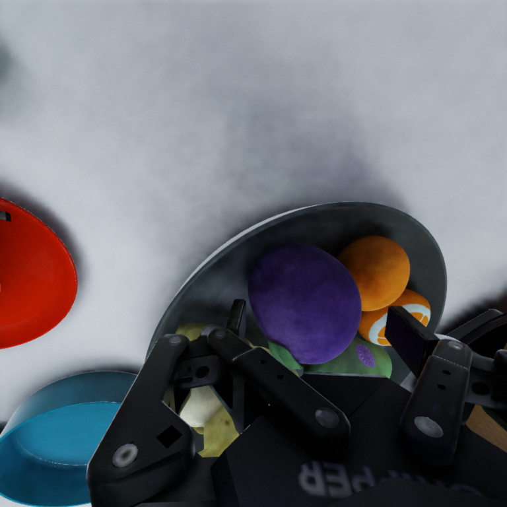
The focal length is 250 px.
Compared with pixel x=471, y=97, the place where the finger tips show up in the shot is lower.
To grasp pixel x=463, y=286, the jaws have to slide right.
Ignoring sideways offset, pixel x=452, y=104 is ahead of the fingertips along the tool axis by 58 mm.
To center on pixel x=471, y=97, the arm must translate right.
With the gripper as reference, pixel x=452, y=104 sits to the right.
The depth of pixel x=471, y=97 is 186 mm.
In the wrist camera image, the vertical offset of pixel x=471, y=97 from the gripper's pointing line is 142 mm up.
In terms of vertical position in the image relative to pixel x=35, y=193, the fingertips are further down.
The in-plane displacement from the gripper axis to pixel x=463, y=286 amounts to 191 mm right and 30 mm down.
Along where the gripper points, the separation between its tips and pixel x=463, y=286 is 126 mm.
